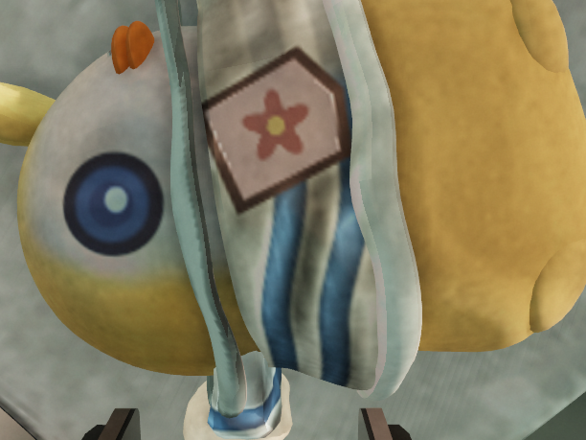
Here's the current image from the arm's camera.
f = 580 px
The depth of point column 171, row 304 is 5 inches.
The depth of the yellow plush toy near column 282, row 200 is 5 inches.
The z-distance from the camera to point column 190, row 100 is 5 inches.
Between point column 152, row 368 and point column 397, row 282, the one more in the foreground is point column 397, row 282.
